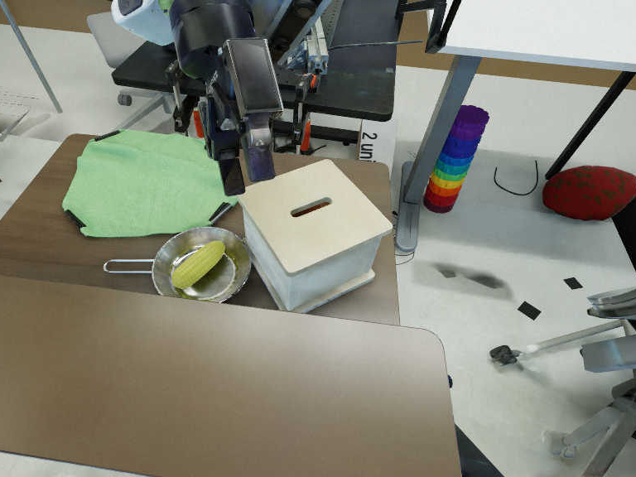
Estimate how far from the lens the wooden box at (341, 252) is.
43.3 cm
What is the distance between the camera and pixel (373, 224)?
46.0 cm
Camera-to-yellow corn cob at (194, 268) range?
49.0 cm
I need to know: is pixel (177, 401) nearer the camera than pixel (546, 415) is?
yes
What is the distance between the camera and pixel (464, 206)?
165.2 cm
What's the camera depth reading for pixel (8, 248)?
51.6 cm
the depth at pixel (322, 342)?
34.2 cm
